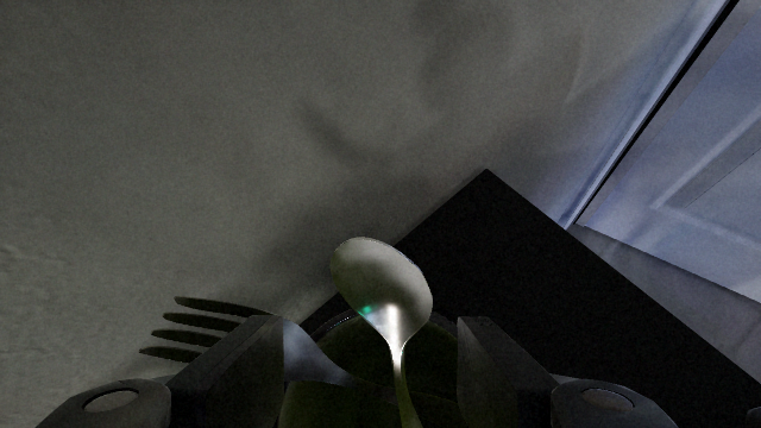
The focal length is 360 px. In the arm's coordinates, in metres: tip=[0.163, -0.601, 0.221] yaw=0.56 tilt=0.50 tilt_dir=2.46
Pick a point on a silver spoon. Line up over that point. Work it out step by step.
Silver spoon: pixel (394, 275)
Spot straight below the gripper: (420, 377)
Error right in the picture ≈ 0.002 m
Error up in the picture ≈ 0.029 m
Picture right, in the arm's axes = (cos(yaw), sin(yaw)) = (cos(0.56), sin(0.56)) = (0.847, 0.531)
Picture up, in the arm's axes = (-sin(yaw), cos(yaw)) = (-0.531, 0.847)
Move = error right × picture right + error up × picture up = 0.002 × (0.847, 0.531) + 0.029 × (-0.531, 0.847) = (-0.014, 0.026) m
New position = tip + move = (0.163, -0.601) + (-0.014, 0.026) = (0.149, -0.575) m
Length of the move = √((-0.014)² + 0.026²) = 0.030 m
Lined up before moving (within 0.02 m)? 0.030 ≥ 0.02, so no
